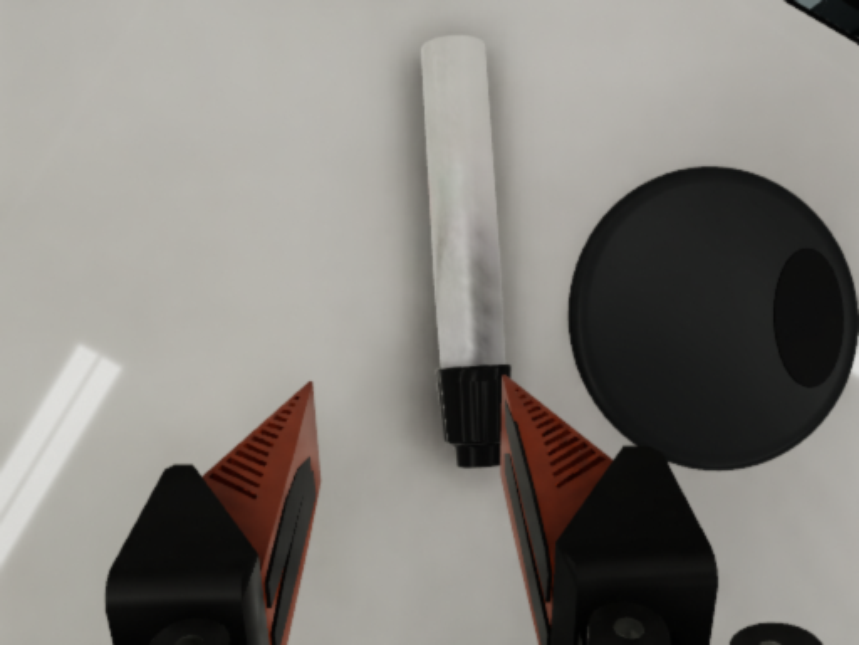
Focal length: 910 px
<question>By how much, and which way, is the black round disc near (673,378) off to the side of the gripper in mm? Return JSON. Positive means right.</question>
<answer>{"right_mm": 78}</answer>
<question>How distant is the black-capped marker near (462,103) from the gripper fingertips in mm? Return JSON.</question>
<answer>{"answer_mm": 98}</answer>
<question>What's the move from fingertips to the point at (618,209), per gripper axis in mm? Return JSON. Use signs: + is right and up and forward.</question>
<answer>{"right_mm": 63, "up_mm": 23, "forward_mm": 86}</answer>
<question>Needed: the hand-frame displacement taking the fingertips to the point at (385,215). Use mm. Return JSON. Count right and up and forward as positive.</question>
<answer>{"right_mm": -5, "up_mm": 24, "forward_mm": 82}</answer>
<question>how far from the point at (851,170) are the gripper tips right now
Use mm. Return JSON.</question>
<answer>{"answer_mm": 174}</answer>
